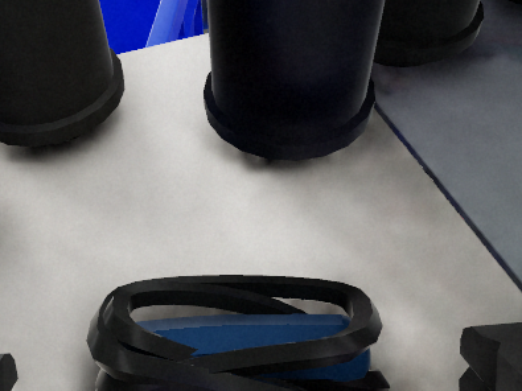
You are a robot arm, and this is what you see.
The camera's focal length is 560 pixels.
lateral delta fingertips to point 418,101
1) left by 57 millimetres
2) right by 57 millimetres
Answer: 2)
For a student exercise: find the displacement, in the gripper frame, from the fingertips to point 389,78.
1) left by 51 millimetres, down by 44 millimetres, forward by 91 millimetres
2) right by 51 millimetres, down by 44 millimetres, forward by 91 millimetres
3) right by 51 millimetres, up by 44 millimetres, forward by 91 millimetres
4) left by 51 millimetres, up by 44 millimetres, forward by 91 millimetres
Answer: 3)
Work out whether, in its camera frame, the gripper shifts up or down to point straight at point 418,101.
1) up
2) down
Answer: 1)
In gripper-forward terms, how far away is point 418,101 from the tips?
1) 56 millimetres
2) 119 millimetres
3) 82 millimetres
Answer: 3)
